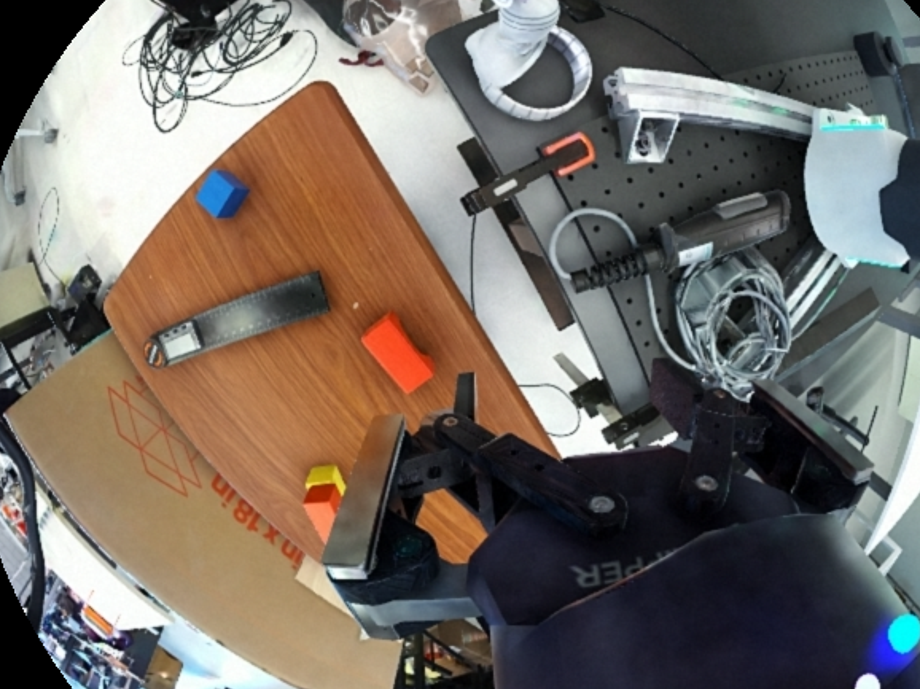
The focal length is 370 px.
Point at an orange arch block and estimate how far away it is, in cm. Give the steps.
Pixel: (382, 339)
Opposite edges: (375, 323), (422, 383)
Size in the image = √((422 - 375)² + (383 - 323)²) = 76 px
Real size ≈ 6.2 cm
Distance = focal length · real size / size in the image = 370 · 6.2 / 76 = 30.2 cm
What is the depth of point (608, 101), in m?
0.271
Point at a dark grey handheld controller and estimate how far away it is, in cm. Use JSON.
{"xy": [704, 242], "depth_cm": 28.7}
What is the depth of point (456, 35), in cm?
23.1
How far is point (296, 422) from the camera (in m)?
0.322
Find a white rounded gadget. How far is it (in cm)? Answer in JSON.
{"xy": [519, 51], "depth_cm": 19.8}
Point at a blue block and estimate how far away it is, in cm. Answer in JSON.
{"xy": [223, 201], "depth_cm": 21.2}
